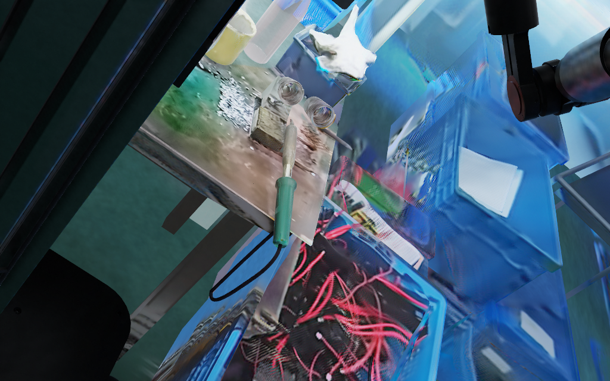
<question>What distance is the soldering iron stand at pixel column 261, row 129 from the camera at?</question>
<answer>That's 111.4 cm.</answer>
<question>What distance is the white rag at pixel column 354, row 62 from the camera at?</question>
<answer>That's 125.3 cm.</answer>
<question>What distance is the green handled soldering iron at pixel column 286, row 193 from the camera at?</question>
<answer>That's 103.4 cm.</answer>
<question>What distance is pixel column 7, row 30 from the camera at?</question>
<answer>That's 41.1 cm.</answer>
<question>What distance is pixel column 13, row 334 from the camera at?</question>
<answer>That's 113.1 cm.</answer>
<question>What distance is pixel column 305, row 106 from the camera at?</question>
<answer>That's 117.5 cm.</answer>
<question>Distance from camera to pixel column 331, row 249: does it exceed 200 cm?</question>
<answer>nope</answer>
